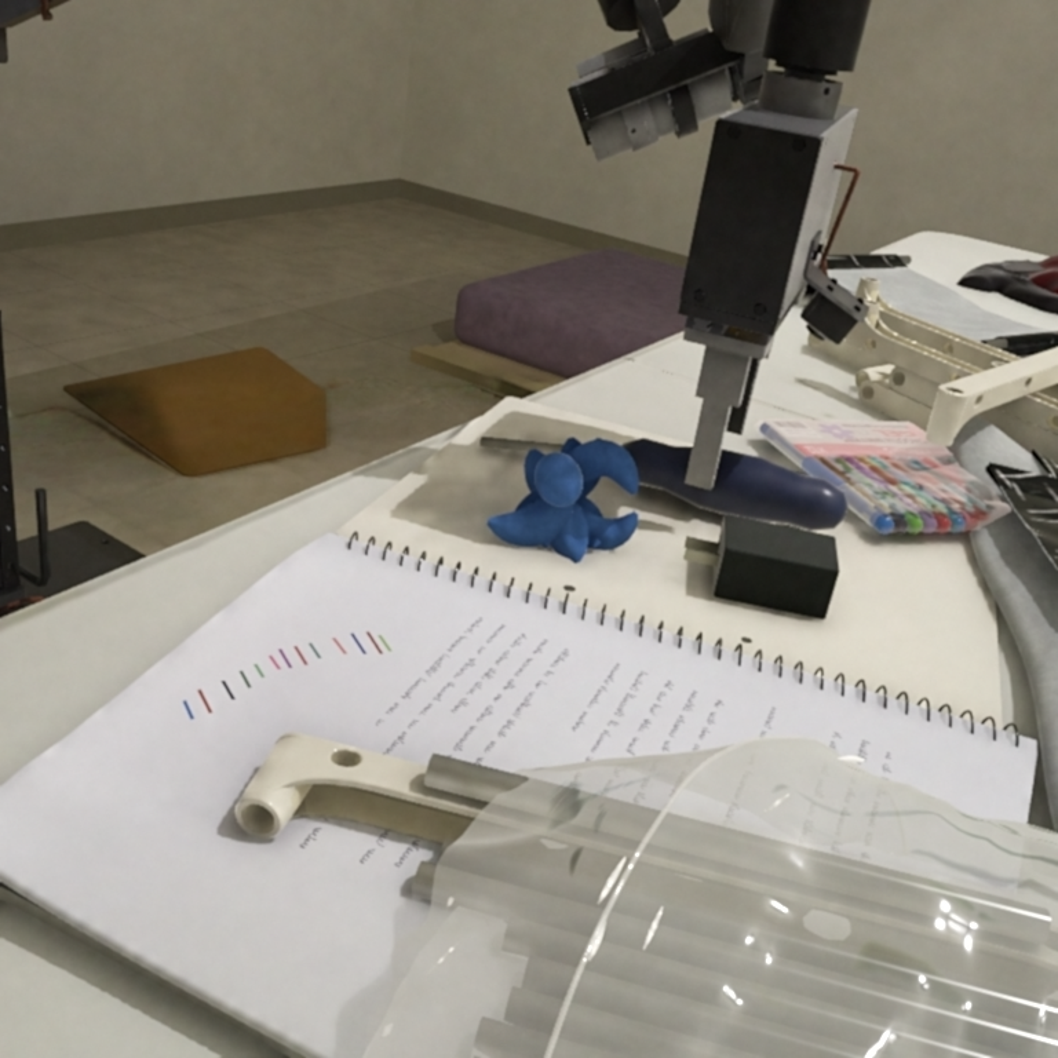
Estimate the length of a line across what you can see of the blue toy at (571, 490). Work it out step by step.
Physical span ≈ 5.4 cm
Edges: (554, 550), (586, 442)
Span in pixels = √((586 − 554)² + (550 − 442)²) = 113 px
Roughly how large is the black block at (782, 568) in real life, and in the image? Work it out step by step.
Physical span ≈ 7.0 cm
Edges: (683, 547), (837, 580)
Span in pixels = √((837 − 683)² + (580 − 547)²) = 157 px
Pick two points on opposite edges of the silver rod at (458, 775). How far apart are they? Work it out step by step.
Physical span ≈ 2.5 cm
Edges: (427, 768), (511, 789)
Span in pixels = √((511 − 427)² + (789 − 768)²) = 87 px
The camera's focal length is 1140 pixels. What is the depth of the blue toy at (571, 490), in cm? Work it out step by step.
Distance from the camera = focal length × physical span / span in pixels = 1140 × 5.4 / 113 = 54.5 cm
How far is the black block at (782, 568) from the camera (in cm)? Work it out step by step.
Distance from the camera = focal length × physical span / span in pixels = 1140 × 7.0 / 157 = 50.8 cm
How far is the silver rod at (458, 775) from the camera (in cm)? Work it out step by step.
Distance from the camera = focal length × physical span / span in pixels = 1140 × 2.5 / 87 = 32.8 cm
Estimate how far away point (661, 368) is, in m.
0.83
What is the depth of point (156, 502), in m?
2.19
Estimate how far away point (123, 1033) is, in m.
0.28
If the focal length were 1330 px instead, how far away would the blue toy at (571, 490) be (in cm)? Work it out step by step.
Distance from the camera = focal length × physical span / span in pixels = 1330 × 5.4 / 113 = 63.6 cm
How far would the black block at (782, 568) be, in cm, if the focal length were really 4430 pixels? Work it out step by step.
Distance from the camera = focal length × physical span / span in pixels = 4430 × 7.0 / 157 = 197.5 cm
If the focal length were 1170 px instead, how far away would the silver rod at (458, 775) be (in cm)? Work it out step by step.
Distance from the camera = focal length × physical span / span in pixels = 1170 × 2.5 / 87 = 33.6 cm
